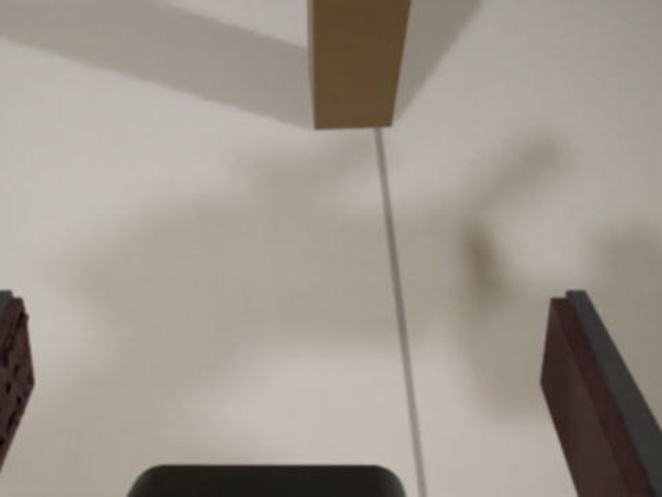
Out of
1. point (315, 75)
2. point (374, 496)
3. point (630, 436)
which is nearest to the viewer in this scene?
point (374, 496)

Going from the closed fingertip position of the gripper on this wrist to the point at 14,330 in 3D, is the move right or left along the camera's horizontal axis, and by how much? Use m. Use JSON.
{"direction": "left", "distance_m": 0.048}

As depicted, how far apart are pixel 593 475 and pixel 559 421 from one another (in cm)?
2.3

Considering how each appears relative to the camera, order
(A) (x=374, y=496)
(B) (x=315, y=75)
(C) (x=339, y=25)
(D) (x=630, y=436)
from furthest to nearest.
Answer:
(B) (x=315, y=75) > (C) (x=339, y=25) > (D) (x=630, y=436) > (A) (x=374, y=496)

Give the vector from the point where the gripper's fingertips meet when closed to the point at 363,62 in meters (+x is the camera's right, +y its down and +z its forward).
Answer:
(0.030, -0.144, 0.526)

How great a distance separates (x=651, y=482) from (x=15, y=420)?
0.346 ft

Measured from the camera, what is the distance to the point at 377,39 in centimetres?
68.9

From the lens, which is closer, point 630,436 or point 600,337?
point 630,436

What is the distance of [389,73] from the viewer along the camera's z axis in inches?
29.06

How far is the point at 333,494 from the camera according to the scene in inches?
3.26

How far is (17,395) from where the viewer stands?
186 millimetres

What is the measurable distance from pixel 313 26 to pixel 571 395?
1.719ft

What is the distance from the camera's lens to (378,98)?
77.6 cm

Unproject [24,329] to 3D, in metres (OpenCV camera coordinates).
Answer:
(-0.056, 0.015, 0.190)

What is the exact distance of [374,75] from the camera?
2.425 feet

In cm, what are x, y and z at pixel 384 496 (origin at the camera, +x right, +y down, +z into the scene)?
(0.4, 1.9, 8.3)

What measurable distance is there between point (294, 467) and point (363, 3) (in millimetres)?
580

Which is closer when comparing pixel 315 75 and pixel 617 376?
pixel 617 376

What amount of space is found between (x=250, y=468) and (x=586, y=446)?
90mm

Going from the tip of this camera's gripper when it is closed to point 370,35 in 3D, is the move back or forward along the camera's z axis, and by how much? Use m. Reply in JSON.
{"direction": "forward", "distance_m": 0.489}

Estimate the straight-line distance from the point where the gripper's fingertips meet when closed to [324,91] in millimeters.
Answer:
582

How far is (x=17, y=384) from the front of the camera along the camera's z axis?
0.186m

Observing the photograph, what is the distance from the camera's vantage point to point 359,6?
648mm

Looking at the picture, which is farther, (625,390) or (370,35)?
(370,35)

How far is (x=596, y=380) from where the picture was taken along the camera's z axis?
167 millimetres

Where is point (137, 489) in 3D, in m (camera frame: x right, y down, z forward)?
(-0.016, 0.020, 0.085)
